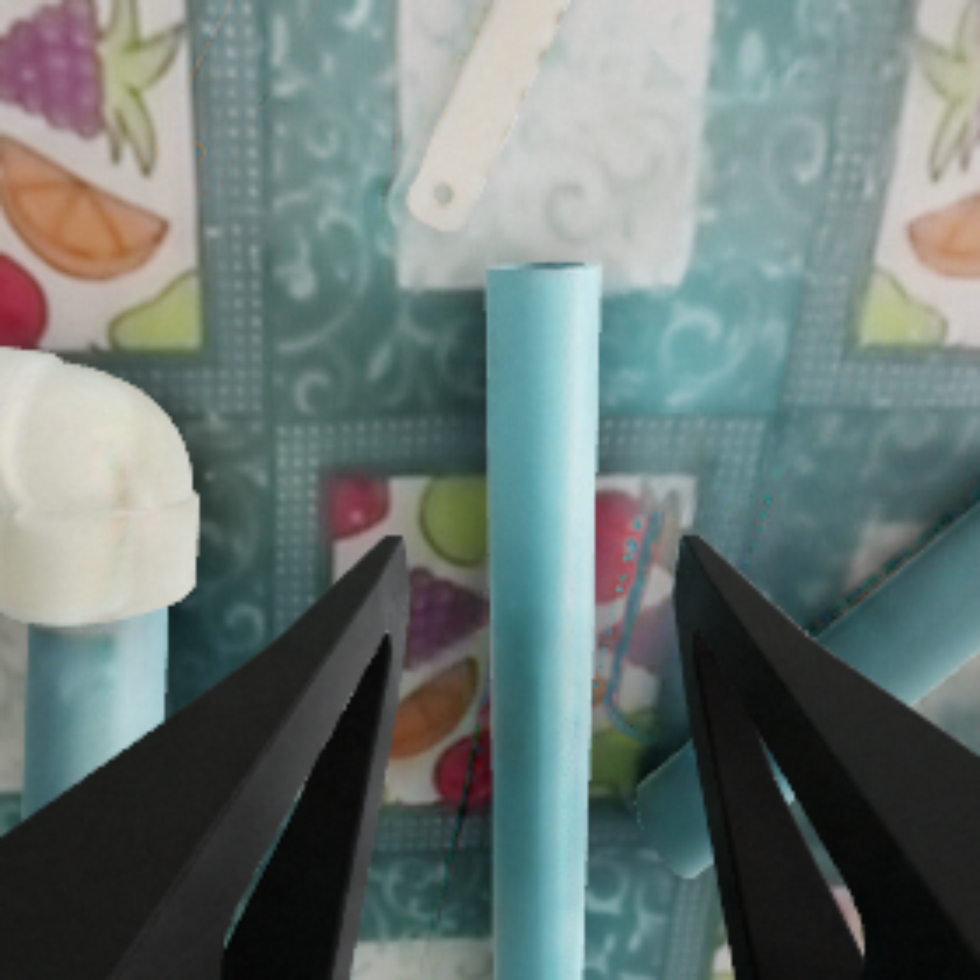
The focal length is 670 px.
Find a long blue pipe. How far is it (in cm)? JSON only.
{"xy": [561, 421], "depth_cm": 11.8}
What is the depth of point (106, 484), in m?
0.111
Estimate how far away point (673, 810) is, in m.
0.143
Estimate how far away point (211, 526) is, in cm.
14.2
